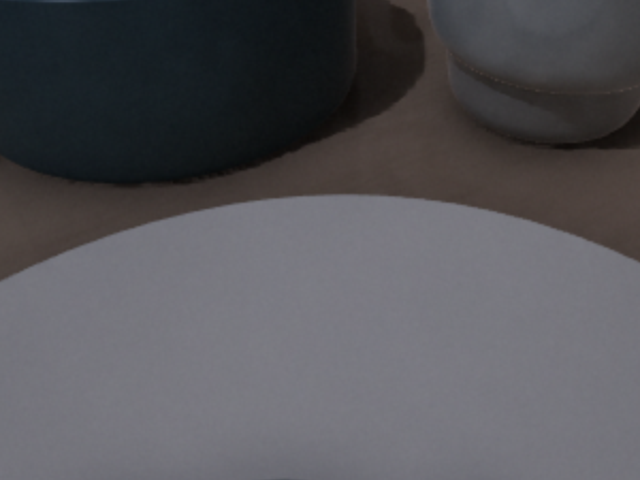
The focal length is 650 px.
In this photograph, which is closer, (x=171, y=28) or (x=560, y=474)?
(x=560, y=474)

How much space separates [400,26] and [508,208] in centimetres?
10.3

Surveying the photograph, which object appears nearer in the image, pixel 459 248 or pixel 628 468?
pixel 628 468

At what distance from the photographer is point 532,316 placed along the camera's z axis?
0.111 meters

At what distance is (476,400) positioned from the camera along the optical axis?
0.100 m

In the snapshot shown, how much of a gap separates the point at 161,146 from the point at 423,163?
68 millimetres

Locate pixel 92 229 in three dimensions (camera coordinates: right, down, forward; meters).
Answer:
(-0.054, -0.003, 0.164)

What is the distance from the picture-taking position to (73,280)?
128mm

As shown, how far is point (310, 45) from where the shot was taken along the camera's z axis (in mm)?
168

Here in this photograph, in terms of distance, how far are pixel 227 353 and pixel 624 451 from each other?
0.065 meters

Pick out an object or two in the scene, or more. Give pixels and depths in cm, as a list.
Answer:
- blue round drip tray [28,82]: 15.5 cm

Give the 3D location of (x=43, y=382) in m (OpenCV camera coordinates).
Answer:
(-0.044, 0.023, 0.111)

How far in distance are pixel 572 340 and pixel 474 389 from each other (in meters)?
0.020

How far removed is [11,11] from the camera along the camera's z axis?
0.467ft

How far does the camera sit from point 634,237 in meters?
0.149

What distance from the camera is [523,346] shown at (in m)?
0.106

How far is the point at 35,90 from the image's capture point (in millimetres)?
156

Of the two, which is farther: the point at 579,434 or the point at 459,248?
the point at 459,248
